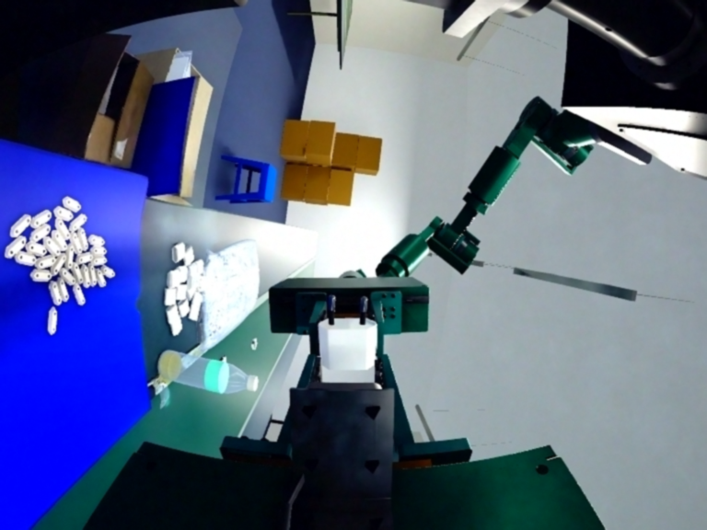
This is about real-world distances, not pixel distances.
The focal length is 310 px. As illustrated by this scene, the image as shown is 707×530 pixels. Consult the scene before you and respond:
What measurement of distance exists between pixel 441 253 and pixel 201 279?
54.7cm

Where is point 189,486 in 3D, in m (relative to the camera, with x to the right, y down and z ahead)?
(-0.051, 0.068, 0.069)

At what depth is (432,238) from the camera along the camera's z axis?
636mm

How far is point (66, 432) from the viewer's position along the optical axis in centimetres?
23.2

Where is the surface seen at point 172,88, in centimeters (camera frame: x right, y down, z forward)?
(-58.6, -57.1, 77.5)

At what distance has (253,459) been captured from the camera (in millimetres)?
89

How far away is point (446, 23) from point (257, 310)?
1283mm

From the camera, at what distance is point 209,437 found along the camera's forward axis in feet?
2.505

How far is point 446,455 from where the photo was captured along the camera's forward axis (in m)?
0.092

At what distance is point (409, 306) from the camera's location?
283mm

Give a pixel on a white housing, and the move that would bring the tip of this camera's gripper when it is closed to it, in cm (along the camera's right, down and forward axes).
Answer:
[336,350], offset (-0.7, -1.1, 0.9)

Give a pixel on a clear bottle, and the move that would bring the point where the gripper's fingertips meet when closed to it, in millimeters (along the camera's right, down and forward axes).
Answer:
(205, 373), offset (-269, 136, 330)

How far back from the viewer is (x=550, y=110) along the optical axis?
47.9cm

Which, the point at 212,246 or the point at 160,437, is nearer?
the point at 160,437

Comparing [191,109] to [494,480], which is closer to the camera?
[494,480]

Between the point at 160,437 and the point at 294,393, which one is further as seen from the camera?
the point at 160,437

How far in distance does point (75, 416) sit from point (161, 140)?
808 mm

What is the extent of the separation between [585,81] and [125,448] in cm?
82.4

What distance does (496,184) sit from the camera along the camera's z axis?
56.6cm
